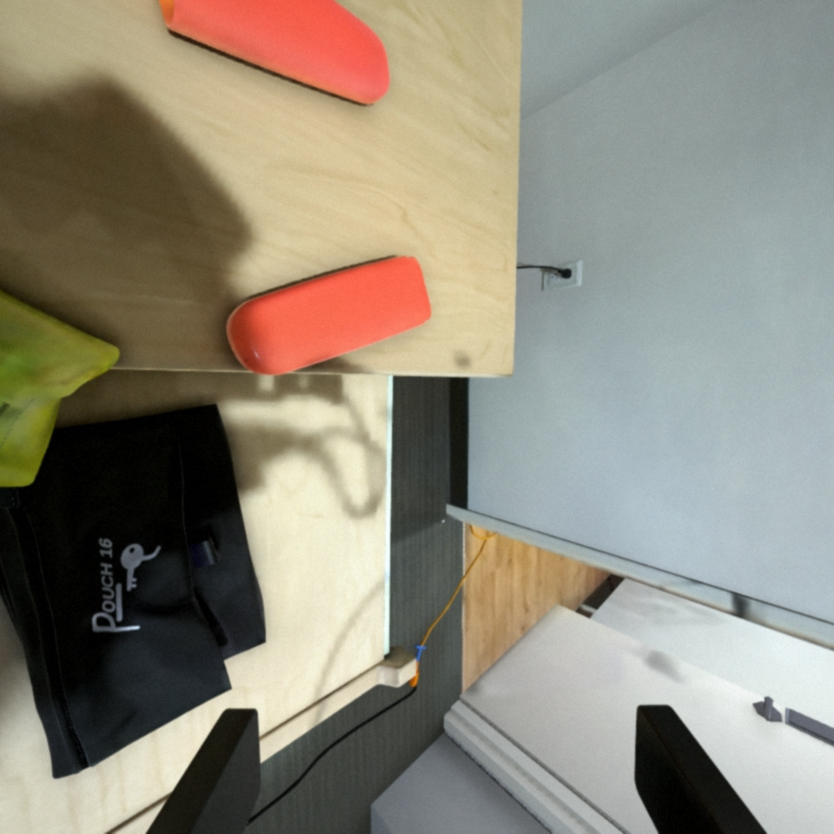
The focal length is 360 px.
sideways + vertical offset from gripper axis to the point at (37, 536)

left: 17.4cm / up: 1.8cm

If the gripper moves 4.4cm in the direction it points, is it still short of the black pouch near (129, 622), or not?

yes

Must the jaws be moved left so they line up with the black pouch near (129, 622)?

yes

Sideways, where's the point at (91, 407) compared to the fingertips?

left: 18.3cm

How far laterally do the gripper fingers have to travel to be aligned with the coral-red case near (358, 319)?

left: 4.2cm

Compute the distance between the fingertips and the point at (397, 301).

18.4cm

